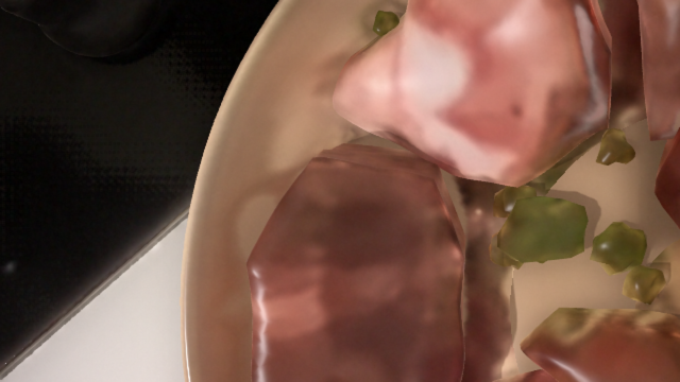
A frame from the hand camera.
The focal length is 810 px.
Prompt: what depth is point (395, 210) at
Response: 185mm.

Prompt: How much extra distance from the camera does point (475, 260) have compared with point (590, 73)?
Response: 38mm.

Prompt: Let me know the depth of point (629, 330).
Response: 192mm.

